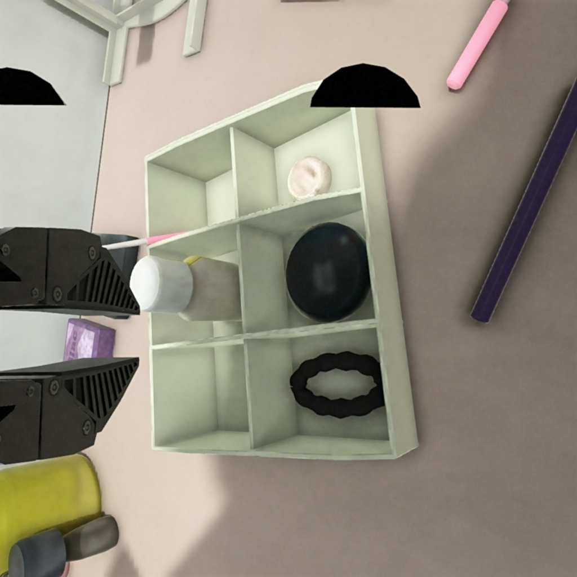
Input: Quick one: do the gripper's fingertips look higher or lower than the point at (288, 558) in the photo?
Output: higher
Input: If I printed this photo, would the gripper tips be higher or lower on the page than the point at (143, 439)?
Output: higher
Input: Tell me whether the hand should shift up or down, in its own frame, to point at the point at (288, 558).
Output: down
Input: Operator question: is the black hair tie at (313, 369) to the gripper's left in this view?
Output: nope
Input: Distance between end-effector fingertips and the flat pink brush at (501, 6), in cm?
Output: 26.3 cm
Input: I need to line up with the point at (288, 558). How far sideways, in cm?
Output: 8.4 cm right
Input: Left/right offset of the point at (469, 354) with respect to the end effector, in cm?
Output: 18.2 cm right
